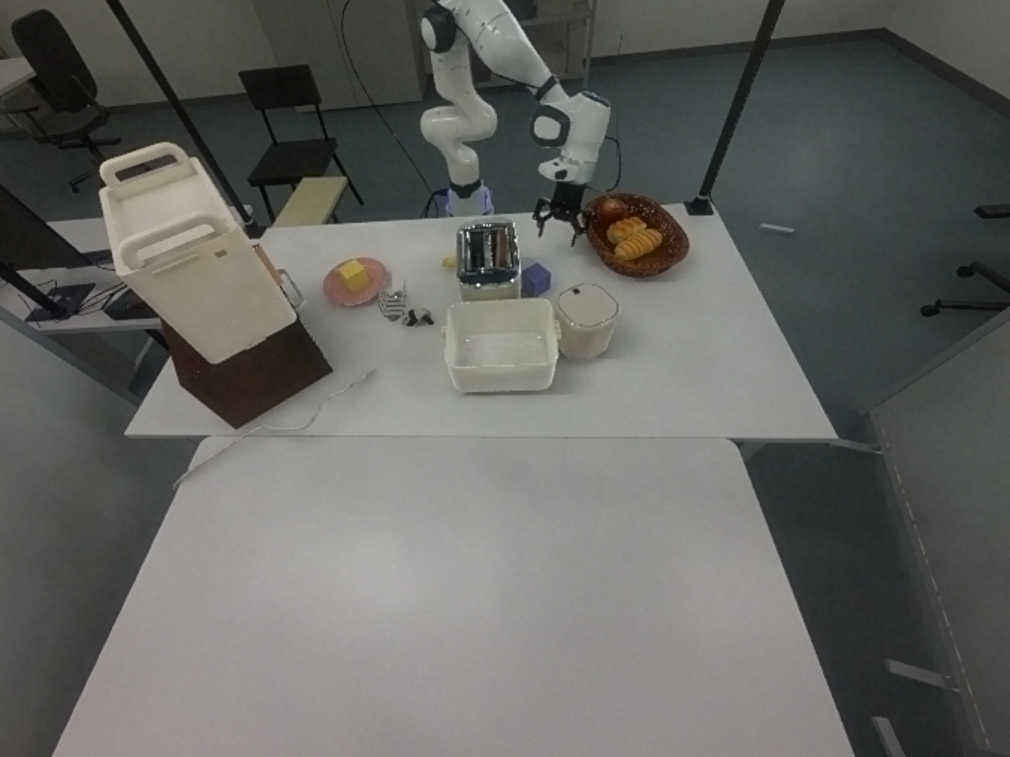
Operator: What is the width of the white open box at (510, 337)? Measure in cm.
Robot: Approx. 25.1 centimetres
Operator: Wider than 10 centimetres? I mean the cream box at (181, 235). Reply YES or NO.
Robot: YES
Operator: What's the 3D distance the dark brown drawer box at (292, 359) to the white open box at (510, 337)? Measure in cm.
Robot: Approx. 53.3 centimetres
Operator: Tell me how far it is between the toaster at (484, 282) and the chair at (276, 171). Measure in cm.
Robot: Approx. 191.9 centimetres
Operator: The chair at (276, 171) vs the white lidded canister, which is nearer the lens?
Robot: The white lidded canister
